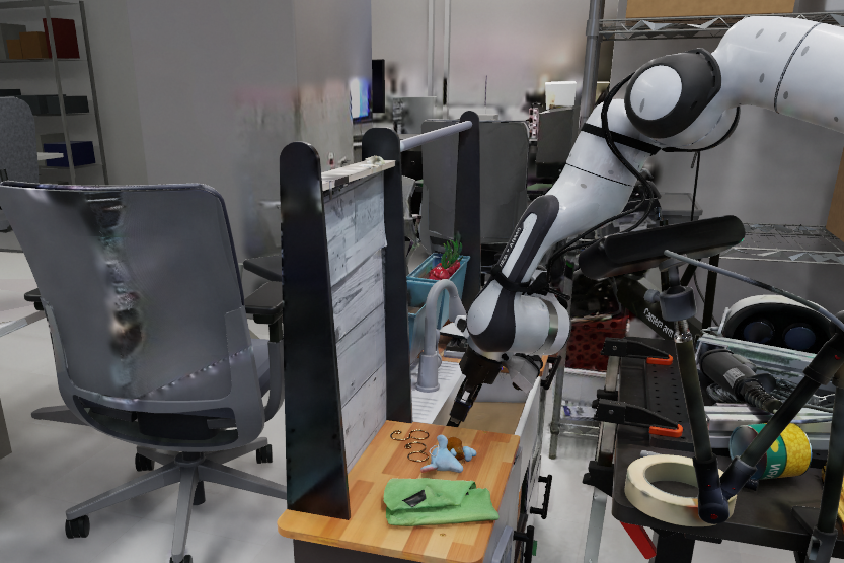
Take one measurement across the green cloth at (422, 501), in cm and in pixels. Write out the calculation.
Real span ~ 15.6 cm
Opposite edges: (386, 503), (490, 499)
Span in pixels = sqrt((490 - 386)**2 + (503 - 499)**2) = 104 px
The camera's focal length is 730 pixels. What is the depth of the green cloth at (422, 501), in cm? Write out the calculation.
Depth = focal length * real span / span in pixels = 730 * 15.6 / 104 = 109.5 cm
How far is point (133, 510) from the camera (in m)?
2.168
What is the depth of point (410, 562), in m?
1.054
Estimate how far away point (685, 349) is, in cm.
68.0
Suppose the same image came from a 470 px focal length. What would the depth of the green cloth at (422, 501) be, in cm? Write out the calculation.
Depth = focal length * real span / span in pixels = 470 * 15.6 / 104 = 70.5 cm
